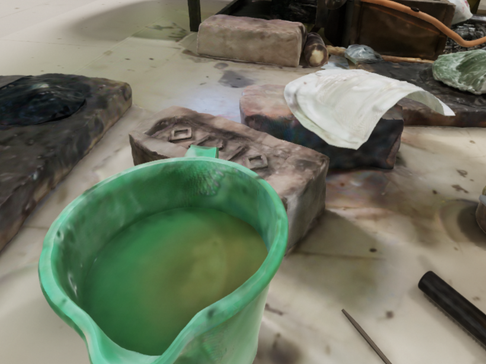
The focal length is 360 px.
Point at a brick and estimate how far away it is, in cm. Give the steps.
Position in the image: (276, 50)
Opposite edges: (198, 31), (304, 46)
Apparent size = sqrt((304 - 198)**2 + (46 - 31)**2) = 107 px
Physical size ~ 25.8 cm
Depth = focal length * physical size / apparent size = 360 * 25.8 / 107 = 86.8 cm
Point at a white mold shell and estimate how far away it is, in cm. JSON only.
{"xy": [313, 96], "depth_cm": 53.4}
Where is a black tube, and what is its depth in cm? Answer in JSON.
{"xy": [438, 292], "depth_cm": 34.7}
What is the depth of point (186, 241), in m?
0.279
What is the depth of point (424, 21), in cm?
89.1
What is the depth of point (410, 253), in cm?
41.2
